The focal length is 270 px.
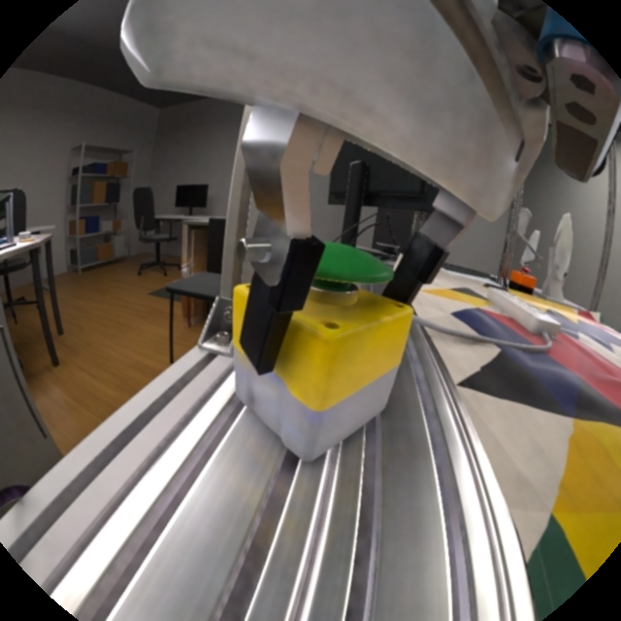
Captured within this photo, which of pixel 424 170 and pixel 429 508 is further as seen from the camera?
pixel 429 508

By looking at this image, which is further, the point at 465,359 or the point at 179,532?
the point at 465,359

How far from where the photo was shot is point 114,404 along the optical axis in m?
0.95

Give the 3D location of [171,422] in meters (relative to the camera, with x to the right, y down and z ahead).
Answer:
(-0.073, 0.059, 0.118)

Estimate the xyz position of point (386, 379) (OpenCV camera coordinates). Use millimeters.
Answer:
(41, 38, 138)

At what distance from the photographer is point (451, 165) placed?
0.07 metres

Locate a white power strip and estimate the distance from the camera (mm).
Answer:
(524,312), 359 mm

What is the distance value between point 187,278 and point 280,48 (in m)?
1.58

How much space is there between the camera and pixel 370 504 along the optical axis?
0.328ft

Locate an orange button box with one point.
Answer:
(521,277)

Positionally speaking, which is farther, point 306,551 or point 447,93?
point 306,551

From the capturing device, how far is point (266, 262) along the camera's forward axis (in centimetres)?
7.4

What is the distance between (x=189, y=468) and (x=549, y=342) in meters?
0.46

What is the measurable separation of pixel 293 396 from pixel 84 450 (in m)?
0.11

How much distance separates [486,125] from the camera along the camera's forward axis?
0.06m

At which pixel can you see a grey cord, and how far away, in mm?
(443, 330), 268 mm

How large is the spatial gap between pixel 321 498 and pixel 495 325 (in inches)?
14.82

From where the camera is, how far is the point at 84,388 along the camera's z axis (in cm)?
97.3

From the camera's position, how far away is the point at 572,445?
0.11 meters

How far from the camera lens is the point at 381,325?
110 mm
